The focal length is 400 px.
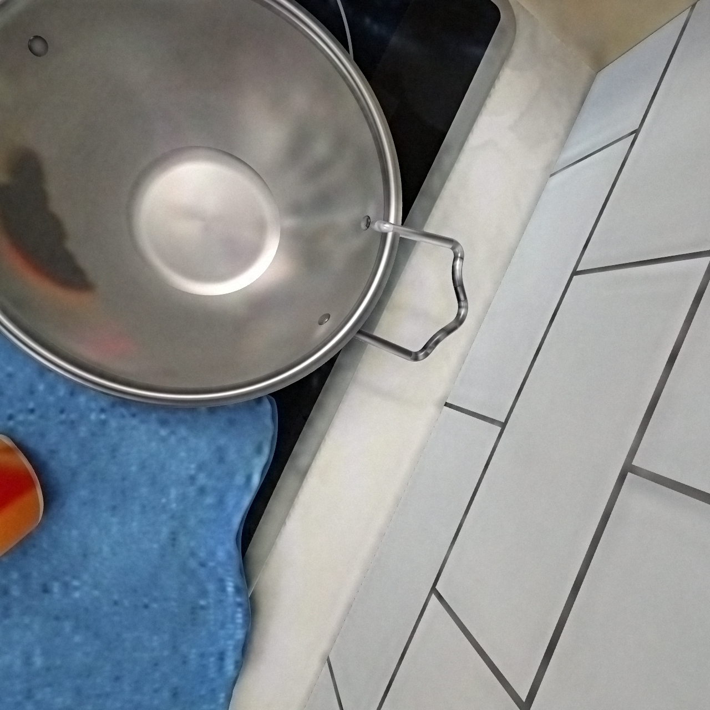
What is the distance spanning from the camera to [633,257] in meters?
0.102

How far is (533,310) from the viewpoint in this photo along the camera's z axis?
128 mm

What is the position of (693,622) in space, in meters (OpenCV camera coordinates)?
(0.051, 0.040, 0.061)

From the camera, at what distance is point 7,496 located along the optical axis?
8.8 cm

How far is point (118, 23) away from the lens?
0.093 m

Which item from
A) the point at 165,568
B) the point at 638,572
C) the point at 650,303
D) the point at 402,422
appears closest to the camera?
the point at 638,572

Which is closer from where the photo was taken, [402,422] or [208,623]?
[208,623]

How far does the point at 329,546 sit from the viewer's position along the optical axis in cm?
14.1

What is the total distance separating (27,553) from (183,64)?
0.434ft

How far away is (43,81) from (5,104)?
10 millimetres

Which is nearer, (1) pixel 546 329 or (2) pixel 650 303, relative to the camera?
(2) pixel 650 303

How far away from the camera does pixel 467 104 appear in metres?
0.140

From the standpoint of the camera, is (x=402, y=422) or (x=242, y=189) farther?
(x=402, y=422)

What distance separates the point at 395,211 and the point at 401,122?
5.3 cm

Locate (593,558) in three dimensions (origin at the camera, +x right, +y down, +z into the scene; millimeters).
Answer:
(46, 39, 78)

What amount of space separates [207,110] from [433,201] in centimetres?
7.5

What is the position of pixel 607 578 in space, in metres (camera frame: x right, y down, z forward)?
(0.046, 0.041, 0.074)

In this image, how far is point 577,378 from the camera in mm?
101

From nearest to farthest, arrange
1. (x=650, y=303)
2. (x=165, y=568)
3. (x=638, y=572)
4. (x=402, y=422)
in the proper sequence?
1. (x=638, y=572)
2. (x=650, y=303)
3. (x=165, y=568)
4. (x=402, y=422)

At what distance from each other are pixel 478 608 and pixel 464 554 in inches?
0.54

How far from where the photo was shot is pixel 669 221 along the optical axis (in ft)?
0.320

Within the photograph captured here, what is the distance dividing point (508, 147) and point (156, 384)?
145mm

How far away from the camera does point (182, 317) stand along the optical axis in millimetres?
114
